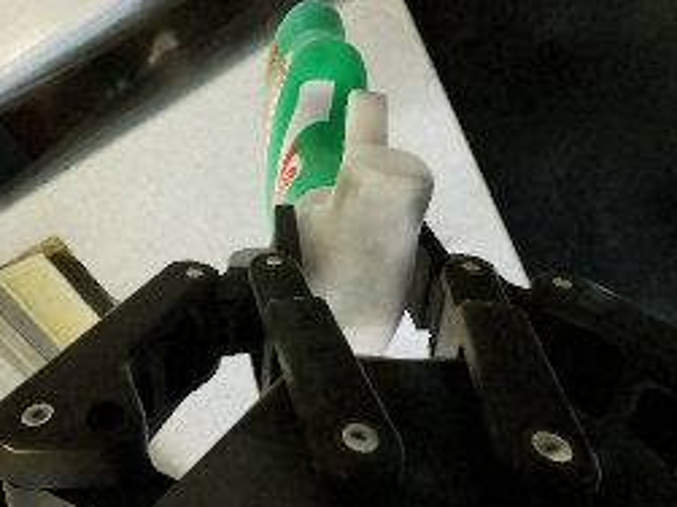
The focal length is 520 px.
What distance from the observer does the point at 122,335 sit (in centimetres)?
9.1

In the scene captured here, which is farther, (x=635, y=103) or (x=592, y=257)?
(x=592, y=257)

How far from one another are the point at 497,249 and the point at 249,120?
28.8 cm

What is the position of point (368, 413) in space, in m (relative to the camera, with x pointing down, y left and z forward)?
(0.022, -0.003, 0.076)

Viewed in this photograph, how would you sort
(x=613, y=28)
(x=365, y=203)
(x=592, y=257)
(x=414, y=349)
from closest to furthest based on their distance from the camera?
(x=365, y=203) < (x=414, y=349) < (x=613, y=28) < (x=592, y=257)

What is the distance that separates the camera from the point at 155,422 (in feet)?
0.337

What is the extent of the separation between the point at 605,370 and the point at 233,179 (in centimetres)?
41.4

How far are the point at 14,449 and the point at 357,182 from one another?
0.276ft

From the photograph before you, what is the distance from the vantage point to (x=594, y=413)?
0.408ft

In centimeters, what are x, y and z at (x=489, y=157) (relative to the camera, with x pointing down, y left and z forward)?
(-27.8, -41.0, 155.1)

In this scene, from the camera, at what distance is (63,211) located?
48.7 centimetres

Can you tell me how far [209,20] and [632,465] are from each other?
1.386 m

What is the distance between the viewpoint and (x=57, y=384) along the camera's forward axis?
78 millimetres

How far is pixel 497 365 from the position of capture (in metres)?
0.091

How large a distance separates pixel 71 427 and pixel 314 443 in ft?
0.115

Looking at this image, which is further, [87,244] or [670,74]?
[670,74]

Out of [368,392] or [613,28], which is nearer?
[368,392]

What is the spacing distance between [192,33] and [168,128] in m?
0.956

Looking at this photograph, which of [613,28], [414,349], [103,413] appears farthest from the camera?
[613,28]

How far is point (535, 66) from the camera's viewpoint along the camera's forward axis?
143.5 cm

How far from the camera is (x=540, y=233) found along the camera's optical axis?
1.698 meters

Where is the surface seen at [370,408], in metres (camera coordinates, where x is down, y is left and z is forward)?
(0.022, -0.004, 0.077)

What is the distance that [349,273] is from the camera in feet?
0.436
